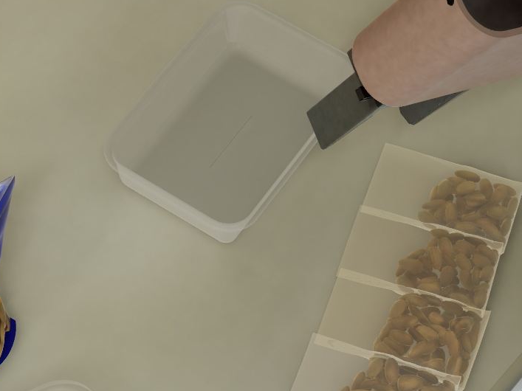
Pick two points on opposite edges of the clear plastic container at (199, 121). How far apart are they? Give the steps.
Real size: about 11.7 cm
Edges: (166, 65), (297, 167)
Size in pixels = sqrt((297 - 166)^2 + (167 - 65)^2) = 166 px
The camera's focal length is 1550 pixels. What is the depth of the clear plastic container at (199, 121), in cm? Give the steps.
Distance from the camera = focal length * real size / size in pixels = 1550 * 11.7 / 166 = 109.2 cm
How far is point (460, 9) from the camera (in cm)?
76.8
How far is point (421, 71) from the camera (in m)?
0.813
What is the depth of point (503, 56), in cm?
82.2
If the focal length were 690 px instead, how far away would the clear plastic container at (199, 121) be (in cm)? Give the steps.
Distance from the camera = focal length * real size / size in pixels = 690 * 11.7 / 166 = 48.6 cm
